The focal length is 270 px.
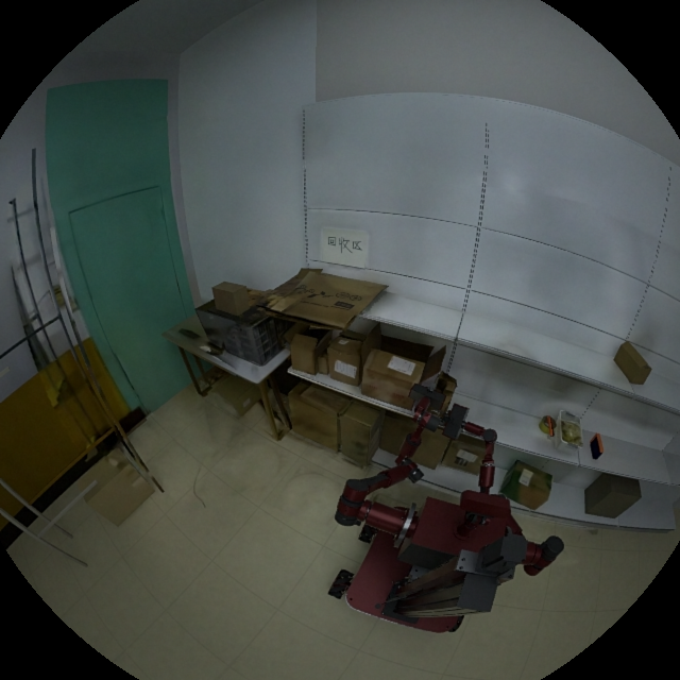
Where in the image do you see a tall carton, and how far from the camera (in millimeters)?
(368, 418), 1492 millimeters

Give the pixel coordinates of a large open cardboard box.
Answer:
[406,369]

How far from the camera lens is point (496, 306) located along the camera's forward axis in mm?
1129

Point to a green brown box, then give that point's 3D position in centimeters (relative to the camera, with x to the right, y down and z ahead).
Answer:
(530,491), at (117.4, 93.2, 120.2)

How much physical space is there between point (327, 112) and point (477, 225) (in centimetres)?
91.4

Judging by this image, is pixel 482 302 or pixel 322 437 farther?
pixel 322 437

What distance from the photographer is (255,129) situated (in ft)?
4.141

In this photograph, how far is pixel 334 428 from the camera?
165.6 cm

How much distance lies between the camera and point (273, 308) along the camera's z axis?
1.148 metres

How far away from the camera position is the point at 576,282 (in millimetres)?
862

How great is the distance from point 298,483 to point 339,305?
1.289 metres

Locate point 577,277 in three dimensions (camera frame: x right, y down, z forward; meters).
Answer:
(1.042, -0.273, 0.852)

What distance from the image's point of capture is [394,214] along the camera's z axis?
116.2 cm

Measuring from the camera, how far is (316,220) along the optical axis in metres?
1.376

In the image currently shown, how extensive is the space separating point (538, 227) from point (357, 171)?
86.4cm

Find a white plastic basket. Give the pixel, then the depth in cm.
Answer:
(566,415), 112.4 cm

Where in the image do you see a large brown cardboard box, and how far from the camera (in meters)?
[327, 436], 1.736 meters

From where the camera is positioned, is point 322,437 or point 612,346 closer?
point 612,346

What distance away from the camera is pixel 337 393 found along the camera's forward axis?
1690 millimetres

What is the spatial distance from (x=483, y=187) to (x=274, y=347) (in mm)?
1439

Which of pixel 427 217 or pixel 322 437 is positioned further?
pixel 322 437

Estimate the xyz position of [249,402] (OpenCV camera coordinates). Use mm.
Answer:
(-791, 541, 2238)
